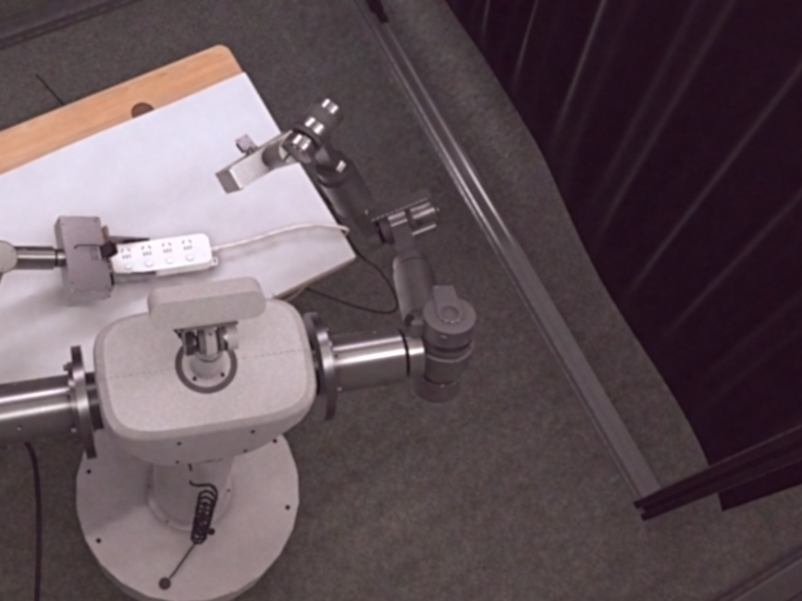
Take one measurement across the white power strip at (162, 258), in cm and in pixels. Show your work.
Real size ~ 7.3 cm
Edges: (160, 239), (165, 274)
Apparent size = sqrt((165 - 160)**2 + (274 - 239)**2) = 35 px
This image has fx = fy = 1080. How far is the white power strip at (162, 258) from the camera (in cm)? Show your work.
Distance from the camera = focal length * real size / apparent size = 1080 * 7.3 / 35 = 225.3 cm
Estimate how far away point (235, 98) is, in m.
2.41
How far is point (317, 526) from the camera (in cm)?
279.0
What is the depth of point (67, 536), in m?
2.69
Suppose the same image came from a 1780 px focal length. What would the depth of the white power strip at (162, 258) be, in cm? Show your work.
Distance from the camera = focal length * real size / apparent size = 1780 * 7.3 / 35 = 371.3 cm
